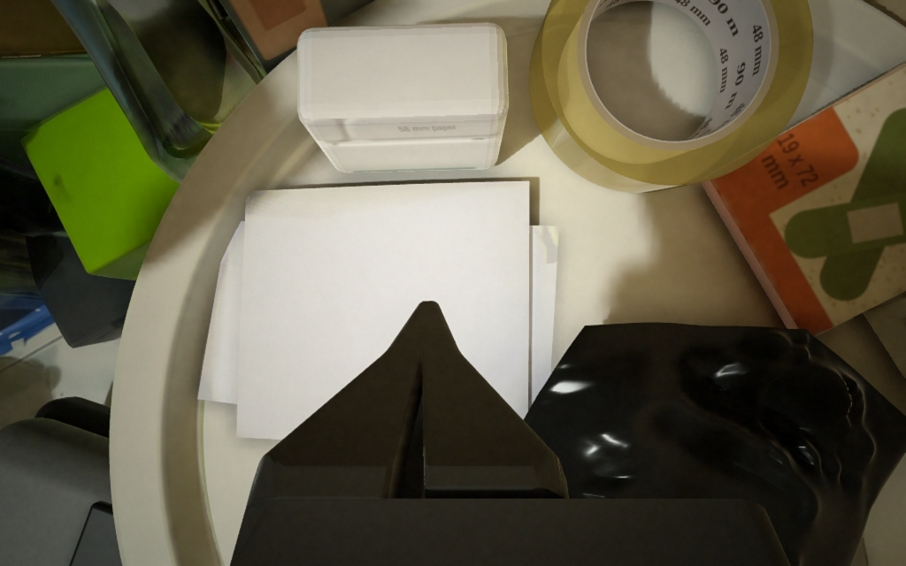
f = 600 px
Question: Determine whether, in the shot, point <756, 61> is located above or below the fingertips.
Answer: above

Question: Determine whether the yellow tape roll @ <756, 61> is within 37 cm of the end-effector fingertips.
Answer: yep

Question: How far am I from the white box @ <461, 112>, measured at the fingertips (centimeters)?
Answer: roughly 9.5 cm

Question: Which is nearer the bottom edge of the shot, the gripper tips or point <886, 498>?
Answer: point <886, 498>

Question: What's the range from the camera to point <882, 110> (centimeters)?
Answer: roughly 26.0 cm

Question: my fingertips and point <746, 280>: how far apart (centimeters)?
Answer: roughly 19.7 cm

